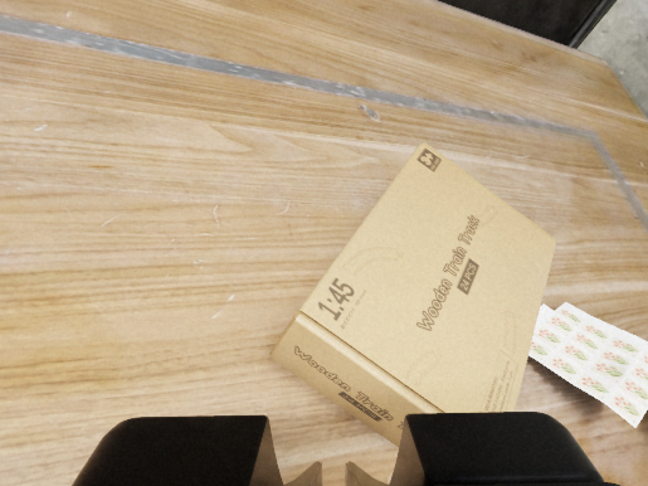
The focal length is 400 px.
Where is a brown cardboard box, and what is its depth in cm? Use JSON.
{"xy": [413, 327], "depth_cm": 24.1}
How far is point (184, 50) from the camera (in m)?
0.37
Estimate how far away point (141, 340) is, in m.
0.25
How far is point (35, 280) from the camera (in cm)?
24.0
